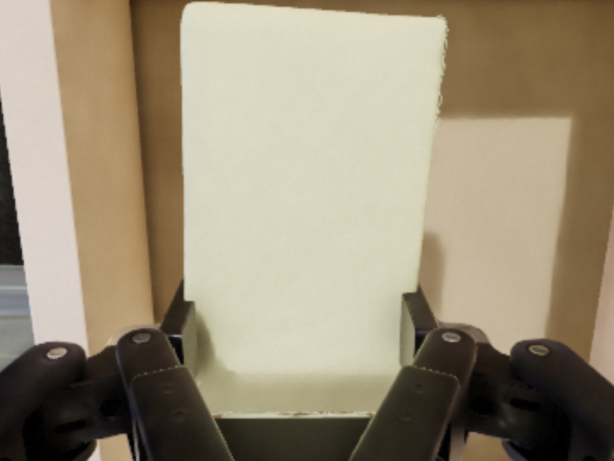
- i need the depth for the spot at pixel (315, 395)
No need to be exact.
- about 0.17 m
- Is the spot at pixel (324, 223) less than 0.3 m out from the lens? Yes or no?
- yes
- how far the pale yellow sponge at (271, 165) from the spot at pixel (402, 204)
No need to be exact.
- about 0.04 m
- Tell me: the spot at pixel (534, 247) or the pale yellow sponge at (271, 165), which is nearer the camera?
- the pale yellow sponge at (271, 165)
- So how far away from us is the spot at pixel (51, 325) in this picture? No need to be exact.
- about 0.21 m
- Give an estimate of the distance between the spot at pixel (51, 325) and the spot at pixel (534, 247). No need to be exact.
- about 0.27 m
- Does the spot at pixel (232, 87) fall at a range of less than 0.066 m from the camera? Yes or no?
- no
